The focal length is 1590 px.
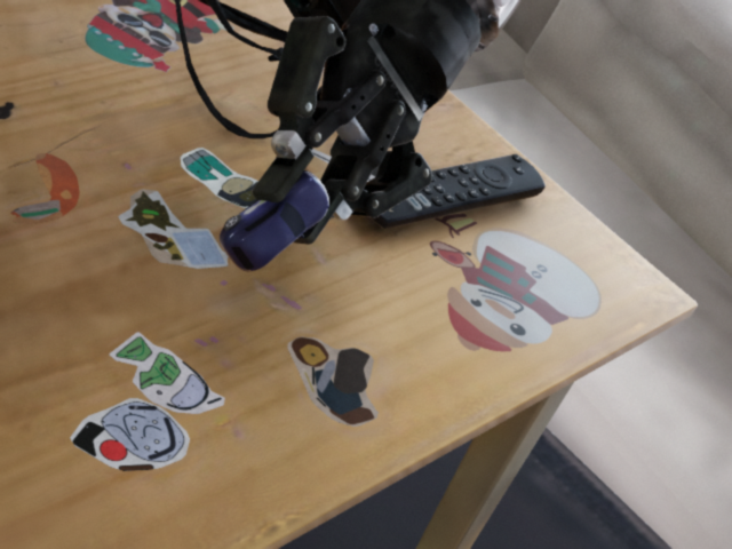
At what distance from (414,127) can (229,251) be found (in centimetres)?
14.8

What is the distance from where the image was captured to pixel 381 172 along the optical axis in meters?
0.978

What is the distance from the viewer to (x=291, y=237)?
2.958 feet

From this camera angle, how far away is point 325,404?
89.4 cm

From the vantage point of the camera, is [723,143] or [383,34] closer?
[383,34]

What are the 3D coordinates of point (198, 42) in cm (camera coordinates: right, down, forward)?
(-11.8, -16.3, 112.3)

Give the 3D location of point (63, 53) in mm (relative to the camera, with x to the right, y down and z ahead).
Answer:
(-200, -147, 1054)

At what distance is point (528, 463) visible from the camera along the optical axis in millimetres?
1712

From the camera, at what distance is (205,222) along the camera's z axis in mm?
976

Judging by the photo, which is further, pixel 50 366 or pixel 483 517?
pixel 483 517

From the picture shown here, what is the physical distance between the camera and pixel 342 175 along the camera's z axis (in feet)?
3.121

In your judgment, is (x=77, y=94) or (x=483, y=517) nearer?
(x=77, y=94)

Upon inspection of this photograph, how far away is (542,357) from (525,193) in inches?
6.11

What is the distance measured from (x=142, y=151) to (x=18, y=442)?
10.61 inches

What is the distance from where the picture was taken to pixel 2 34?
1045 millimetres

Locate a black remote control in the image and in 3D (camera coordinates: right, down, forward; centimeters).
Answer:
[492,185], at (8.7, -6.1, 109.3)

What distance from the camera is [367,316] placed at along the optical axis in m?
0.966

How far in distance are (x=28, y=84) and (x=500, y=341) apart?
0.342 m
